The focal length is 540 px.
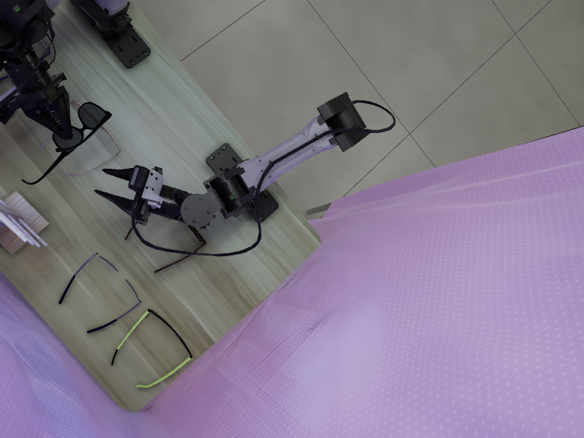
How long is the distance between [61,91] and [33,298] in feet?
1.484

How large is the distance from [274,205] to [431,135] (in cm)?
129.8

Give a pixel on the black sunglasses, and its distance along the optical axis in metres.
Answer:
(96, 118), 0.945 metres

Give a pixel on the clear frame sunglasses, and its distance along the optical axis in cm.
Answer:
[128, 286], 115.1 cm

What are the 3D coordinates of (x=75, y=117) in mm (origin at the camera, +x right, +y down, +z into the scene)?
(-472, -221, 1186)

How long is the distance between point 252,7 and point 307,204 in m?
0.805

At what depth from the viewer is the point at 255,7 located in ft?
7.065

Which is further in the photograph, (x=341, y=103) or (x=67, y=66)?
(x=67, y=66)

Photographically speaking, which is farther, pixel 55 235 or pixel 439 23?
pixel 439 23

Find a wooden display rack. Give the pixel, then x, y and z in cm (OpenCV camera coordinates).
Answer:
(14, 222), at (-48.6, 0.6, 95.4)

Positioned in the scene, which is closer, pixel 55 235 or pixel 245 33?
pixel 55 235

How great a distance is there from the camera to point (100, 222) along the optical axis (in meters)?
1.184

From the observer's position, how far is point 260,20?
7.073ft

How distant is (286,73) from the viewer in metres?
2.173

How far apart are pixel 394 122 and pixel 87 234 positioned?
685 mm

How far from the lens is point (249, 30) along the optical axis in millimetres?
2136

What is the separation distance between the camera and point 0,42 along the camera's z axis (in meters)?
0.821

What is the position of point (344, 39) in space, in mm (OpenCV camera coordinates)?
(218, -752, 2276)

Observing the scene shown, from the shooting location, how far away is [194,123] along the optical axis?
4.179 feet

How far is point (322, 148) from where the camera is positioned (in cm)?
96.6
